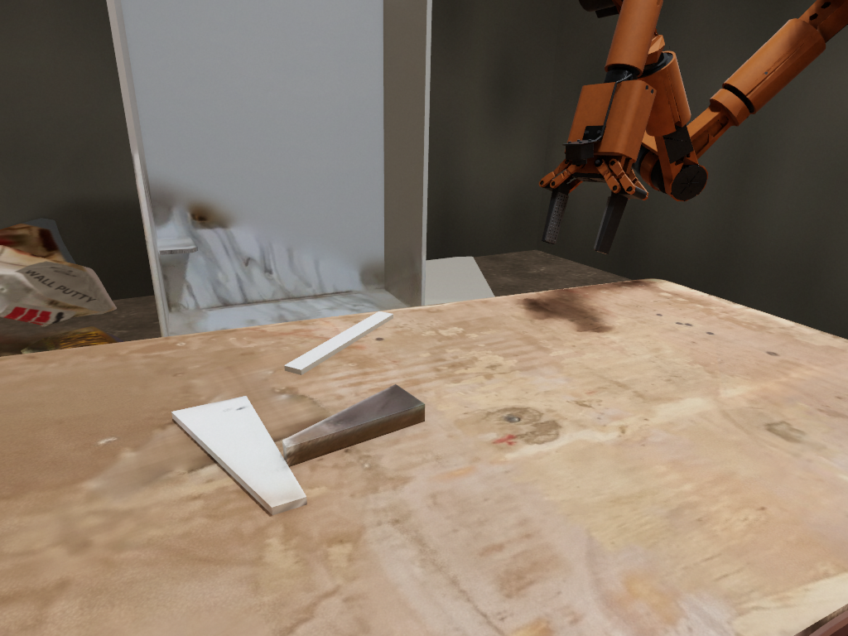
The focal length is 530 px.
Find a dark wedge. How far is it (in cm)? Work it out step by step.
Location: (346, 431)
Edges: (283, 446), (419, 399)
Span in pixels = √((419 - 283)² + (446 - 399)²) = 144 px
True span ≈ 11.9 cm
Distance from the camera = focal length × true span / span in pixels = 530 × 11.9 / 144 = 43.8 cm
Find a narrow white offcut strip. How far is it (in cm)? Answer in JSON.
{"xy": [354, 333], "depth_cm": 61.3}
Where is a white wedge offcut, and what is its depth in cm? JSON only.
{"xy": [282, 493], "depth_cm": 34.7}
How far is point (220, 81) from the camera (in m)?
1.813
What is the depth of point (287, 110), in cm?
193.1
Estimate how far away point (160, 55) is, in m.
1.718
